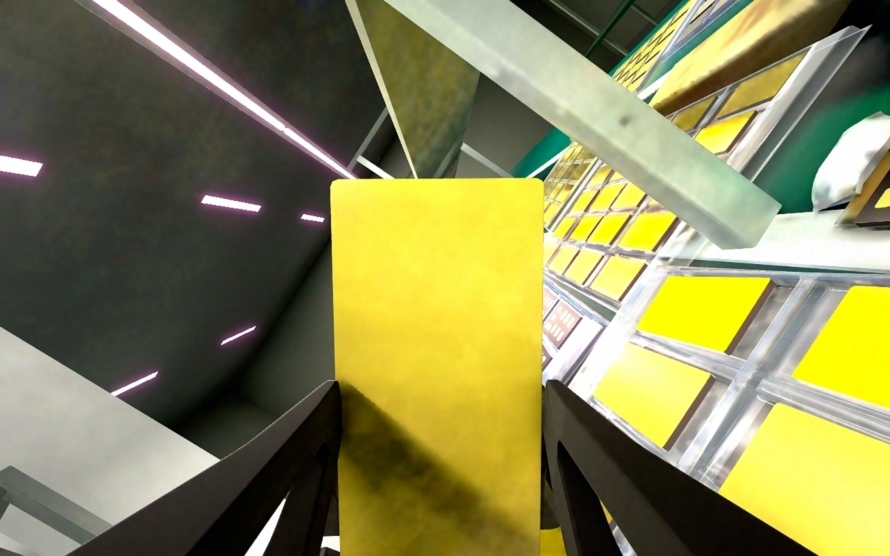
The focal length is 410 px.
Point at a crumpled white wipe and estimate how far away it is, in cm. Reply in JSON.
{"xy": [863, 148], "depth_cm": 29.3}
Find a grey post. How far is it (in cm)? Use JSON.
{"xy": [565, 76], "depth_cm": 35.0}
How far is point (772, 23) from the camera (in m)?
0.59
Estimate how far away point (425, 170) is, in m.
1.83
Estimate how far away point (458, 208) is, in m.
0.10
